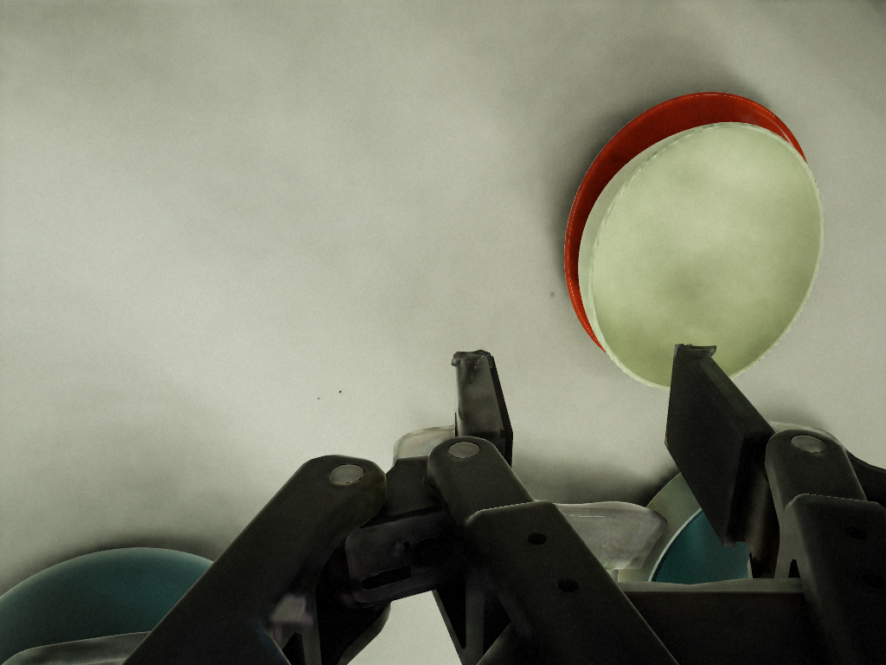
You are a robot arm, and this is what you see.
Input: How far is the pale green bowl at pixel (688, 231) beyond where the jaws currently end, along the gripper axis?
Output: Approximately 11.0 centimeters.
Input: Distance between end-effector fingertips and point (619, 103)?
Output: Around 12.7 centimeters, I'd say.
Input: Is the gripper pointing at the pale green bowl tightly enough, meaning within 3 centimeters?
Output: No
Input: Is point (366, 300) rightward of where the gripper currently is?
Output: No
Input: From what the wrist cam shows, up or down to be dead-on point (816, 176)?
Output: Go up.
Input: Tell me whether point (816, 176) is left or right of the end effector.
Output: Right!
